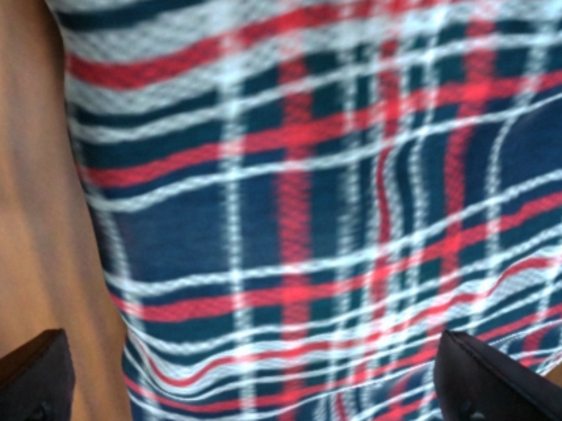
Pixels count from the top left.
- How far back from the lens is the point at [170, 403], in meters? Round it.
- 0.13 m
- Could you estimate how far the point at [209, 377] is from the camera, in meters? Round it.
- 0.12 m
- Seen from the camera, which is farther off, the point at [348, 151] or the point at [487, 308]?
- the point at [487, 308]
